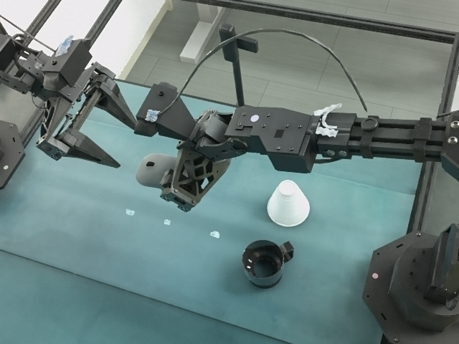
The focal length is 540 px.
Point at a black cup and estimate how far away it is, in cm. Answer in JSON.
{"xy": [259, 251], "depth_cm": 97.2}
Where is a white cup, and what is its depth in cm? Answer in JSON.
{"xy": [289, 206], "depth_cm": 98.2}
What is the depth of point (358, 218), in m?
1.013
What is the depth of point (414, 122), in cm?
56.6
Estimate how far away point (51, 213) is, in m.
1.093
